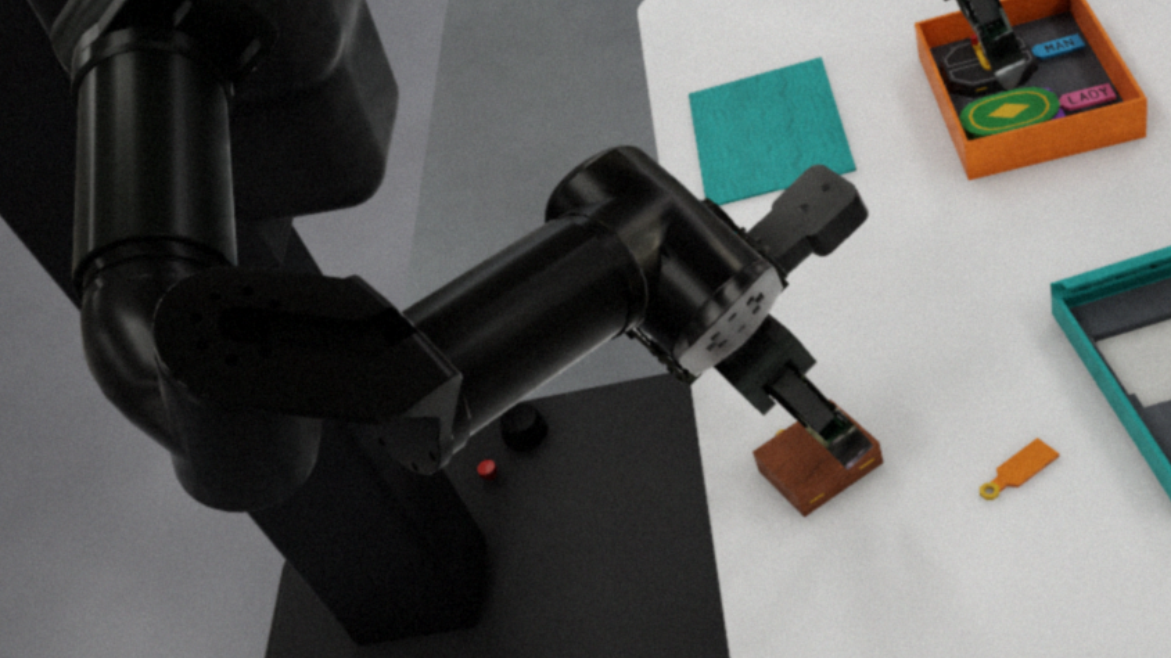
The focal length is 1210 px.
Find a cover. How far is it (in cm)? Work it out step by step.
Location: (761, 128)
Opposite edges: (697, 149), (839, 113)
Size in pixels = √((839 − 697)² + (149 − 113)²) = 146 px
True size ≈ 15.4 cm
Distance from the camera = focal length × true size / size in pixels = 1210 × 15.4 / 146 = 127.6 cm
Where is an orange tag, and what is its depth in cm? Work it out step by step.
Location: (1040, 456)
Opposite edges: (981, 497), (1049, 446)
Size in pixels = √((1049 − 981)² + (497 − 446)²) = 85 px
True size ≈ 6.8 cm
Distance from the camera = focal length × true size / size in pixels = 1210 × 6.8 / 85 = 96.8 cm
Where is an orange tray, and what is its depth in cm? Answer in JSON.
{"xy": [1117, 121], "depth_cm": 111.5}
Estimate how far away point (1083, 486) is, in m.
0.91
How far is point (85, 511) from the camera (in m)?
2.45
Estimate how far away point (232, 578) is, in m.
2.19
